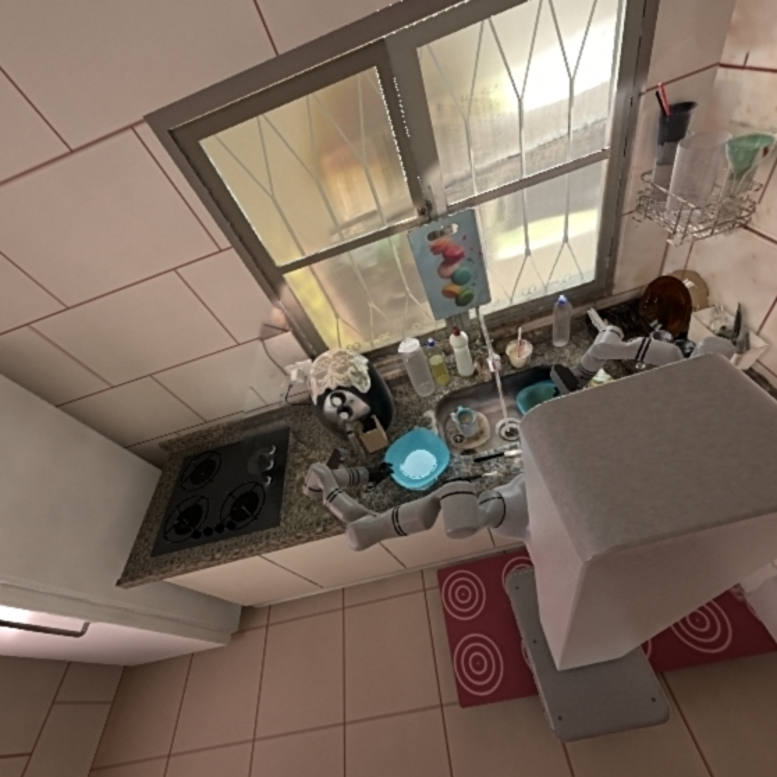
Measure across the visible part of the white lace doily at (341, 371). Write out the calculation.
Real size ≈ 21.9 cm
Edge pixels: (307, 380), (367, 366)
Size in pixels = √((367 - 307)² + (380 - 366)²) = 62 px
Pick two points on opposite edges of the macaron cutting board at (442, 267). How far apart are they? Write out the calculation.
Real size ≈ 22.6 cm
Edge pixels: (419, 275), (483, 254)
Size in pixels = √((483 - 419)² + (275 - 254)²) = 67 px
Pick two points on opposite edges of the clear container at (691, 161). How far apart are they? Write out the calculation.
Real size ≈ 11.5 cm
Edge pixels: (675, 156), (719, 171)
Size in pixels = √((719 - 675)² + (171 - 156)²) = 46 px
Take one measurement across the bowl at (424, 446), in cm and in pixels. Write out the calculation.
Real size ≈ 21.7 cm
Edge pixels: (391, 475), (442, 441)
Size in pixels = √((442 - 391)² + (475 - 441)²) = 61 px
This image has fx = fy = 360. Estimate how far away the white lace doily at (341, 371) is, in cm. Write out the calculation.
Distance = focal length × real size / size in pixels = 360 × 21.9 / 62 = 127.2 cm
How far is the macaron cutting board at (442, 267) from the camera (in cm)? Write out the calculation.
Distance = focal length × real size / size in pixels = 360 × 22.6 / 67 = 121.4 cm
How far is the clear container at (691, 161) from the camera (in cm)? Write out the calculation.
Distance = focal length × real size / size in pixels = 360 × 11.5 / 46 = 90.0 cm
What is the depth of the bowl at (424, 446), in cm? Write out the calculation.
Distance = focal length × real size / size in pixels = 360 × 21.7 / 61 = 128.1 cm
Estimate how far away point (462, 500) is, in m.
0.751
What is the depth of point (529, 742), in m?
1.384
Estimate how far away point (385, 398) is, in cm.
134.8
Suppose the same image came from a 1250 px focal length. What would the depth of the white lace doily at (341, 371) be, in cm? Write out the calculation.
Distance = focal length × real size / size in pixels = 1250 × 21.9 / 62 = 441.5 cm
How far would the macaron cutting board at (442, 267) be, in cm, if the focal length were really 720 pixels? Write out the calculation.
Distance = focal length × real size / size in pixels = 720 × 22.6 / 67 = 242.9 cm
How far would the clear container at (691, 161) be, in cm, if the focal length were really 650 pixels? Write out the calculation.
Distance = focal length × real size / size in pixels = 650 × 11.5 / 46 = 162.5 cm
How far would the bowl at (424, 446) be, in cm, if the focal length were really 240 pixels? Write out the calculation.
Distance = focal length × real size / size in pixels = 240 × 21.7 / 61 = 85.4 cm
